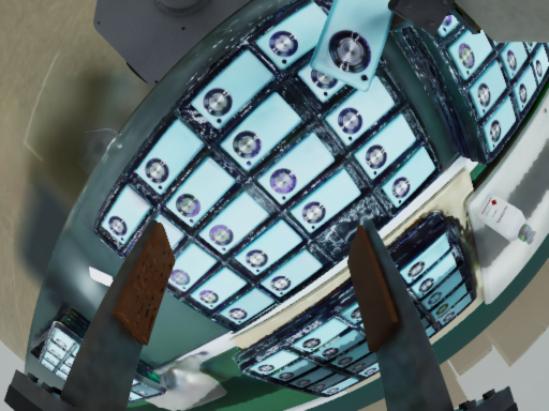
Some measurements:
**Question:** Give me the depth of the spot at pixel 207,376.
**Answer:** 22.7 in

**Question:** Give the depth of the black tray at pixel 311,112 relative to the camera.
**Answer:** 12.1 in

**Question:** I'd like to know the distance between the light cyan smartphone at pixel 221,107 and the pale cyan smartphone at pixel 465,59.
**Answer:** 14.2 in

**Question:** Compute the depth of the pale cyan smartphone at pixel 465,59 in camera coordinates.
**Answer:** 8.6 in

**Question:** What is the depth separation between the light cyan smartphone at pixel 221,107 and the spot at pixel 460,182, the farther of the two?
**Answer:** 2.9 in

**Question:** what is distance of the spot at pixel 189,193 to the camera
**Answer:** 13.3 in

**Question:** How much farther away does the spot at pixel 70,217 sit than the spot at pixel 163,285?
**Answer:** 9.8 in

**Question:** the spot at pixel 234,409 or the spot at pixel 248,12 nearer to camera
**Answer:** the spot at pixel 248,12

